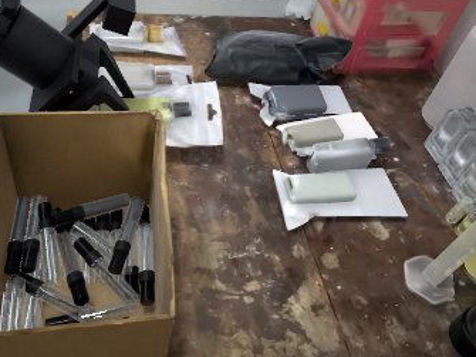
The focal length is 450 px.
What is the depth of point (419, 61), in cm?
65.6
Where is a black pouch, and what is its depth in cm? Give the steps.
Pixel: (299, 56)
Endpoints: (213, 58), (343, 58)
Span in pixels = 343 - 213 = 130 px
Real span ≈ 17.0 cm
Depth = focal length × real span / span in pixels = 450 × 17.0 / 130 = 58.8 cm
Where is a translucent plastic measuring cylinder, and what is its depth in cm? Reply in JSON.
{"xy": [421, 282], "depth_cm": 42.9}
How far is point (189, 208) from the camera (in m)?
0.461
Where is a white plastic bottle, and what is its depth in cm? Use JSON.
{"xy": [473, 77], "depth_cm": 52.4}
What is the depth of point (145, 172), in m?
0.419
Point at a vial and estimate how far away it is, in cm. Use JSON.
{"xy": [67, 215], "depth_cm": 39.1}
